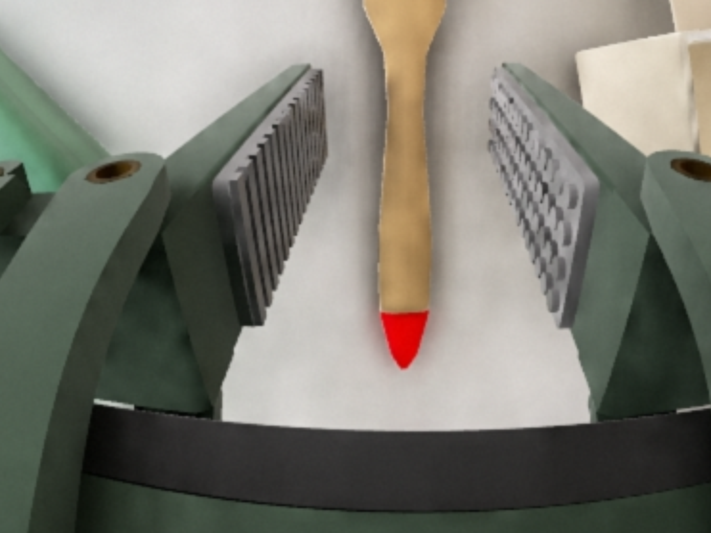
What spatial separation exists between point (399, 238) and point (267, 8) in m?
0.073

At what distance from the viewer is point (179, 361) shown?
0.178 feet

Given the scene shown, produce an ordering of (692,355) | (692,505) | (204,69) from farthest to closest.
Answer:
(204,69)
(692,355)
(692,505)

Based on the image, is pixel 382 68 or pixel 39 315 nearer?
pixel 39 315

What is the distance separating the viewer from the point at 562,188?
6.0 cm

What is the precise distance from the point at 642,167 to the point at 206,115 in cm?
11.5

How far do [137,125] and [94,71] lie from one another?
0.021m

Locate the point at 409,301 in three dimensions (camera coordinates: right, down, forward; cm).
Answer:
(1.5, 1.0, 14.6)

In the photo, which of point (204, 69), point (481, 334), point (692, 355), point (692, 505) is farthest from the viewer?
point (481, 334)

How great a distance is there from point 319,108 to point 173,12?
5.8 cm

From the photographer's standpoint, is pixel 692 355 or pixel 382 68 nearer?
pixel 692 355

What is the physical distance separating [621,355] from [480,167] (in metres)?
0.102

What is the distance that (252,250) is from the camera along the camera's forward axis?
65 millimetres

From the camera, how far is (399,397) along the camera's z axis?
16.1 centimetres

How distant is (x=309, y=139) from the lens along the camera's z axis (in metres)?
0.101

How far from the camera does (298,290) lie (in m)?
0.150

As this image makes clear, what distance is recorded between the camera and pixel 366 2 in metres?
0.121

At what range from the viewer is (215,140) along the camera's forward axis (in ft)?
0.225

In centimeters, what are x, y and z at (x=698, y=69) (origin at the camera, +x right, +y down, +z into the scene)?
(8.1, -4.5, 9.8)

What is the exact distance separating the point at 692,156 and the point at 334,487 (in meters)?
0.047

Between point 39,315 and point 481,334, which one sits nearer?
point 39,315

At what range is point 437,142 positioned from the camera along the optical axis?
0.464 ft

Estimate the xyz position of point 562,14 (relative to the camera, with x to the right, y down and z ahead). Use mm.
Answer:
(61, -74, 133)
